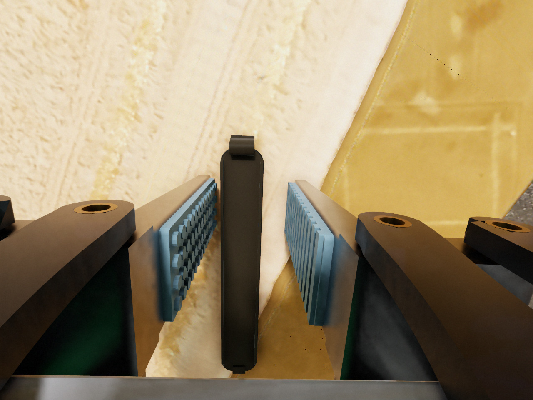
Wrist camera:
Q: Teleop here, how wide is the long black bar so I can set the jaws? (in centimeters) Reply in plain English.
A: To fit around the long black bar, the fingers should spread 1.7 cm.
Q: Estimate the camera's range to the long black bar. (in centimeters) Reply in plain English.
A: Looking through the camera, the long black bar is about 12.2 cm away.
